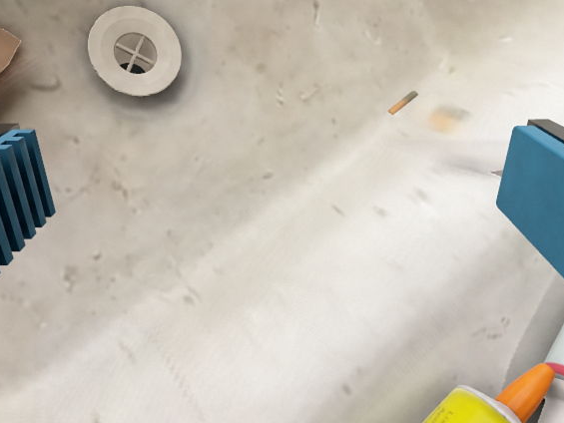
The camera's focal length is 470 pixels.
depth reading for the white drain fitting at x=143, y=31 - 10.7 in
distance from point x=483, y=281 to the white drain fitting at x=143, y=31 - 8.8 in
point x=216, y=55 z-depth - 11.5 in
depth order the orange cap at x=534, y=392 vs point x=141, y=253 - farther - point x=141, y=253
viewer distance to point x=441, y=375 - 7.4 in
